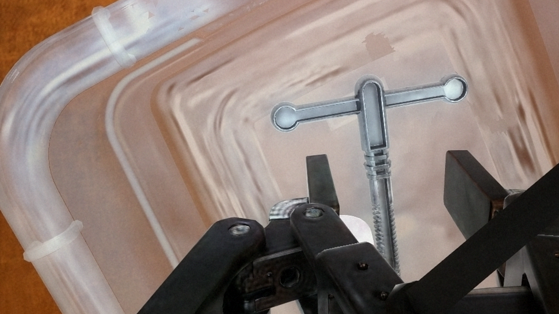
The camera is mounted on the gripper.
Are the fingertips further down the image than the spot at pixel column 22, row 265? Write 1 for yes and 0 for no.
0

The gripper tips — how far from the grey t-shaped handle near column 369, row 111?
approx. 11.6 cm

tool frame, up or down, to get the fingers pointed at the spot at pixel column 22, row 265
down

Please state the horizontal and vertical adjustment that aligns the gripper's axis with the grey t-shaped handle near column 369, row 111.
right by 1.5 cm, down by 1.2 cm

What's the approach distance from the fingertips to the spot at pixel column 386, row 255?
approx. 10.4 cm

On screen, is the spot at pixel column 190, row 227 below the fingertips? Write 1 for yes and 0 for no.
1

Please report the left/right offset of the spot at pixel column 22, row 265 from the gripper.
left by 18.7 cm

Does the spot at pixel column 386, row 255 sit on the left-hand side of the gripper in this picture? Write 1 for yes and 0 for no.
0

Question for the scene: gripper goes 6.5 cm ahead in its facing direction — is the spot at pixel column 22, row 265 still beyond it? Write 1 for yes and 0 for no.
1

